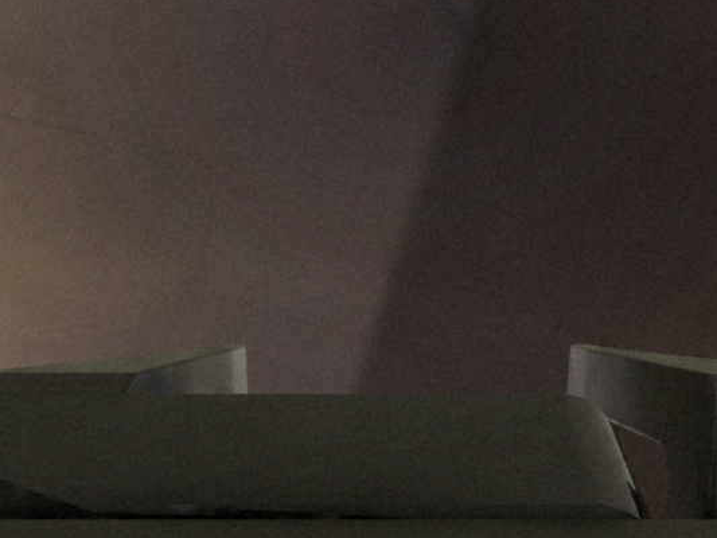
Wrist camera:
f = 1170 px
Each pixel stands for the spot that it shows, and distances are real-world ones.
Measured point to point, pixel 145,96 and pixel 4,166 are seven inches apart.
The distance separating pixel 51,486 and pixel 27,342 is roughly forty-eight inches.
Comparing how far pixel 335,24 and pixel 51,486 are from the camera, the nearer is pixel 51,486.
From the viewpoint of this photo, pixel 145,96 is forty-two inches away.
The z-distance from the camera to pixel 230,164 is forty-four inches.
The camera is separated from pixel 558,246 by forty-six inches.
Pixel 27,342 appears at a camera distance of fifty-one inches.
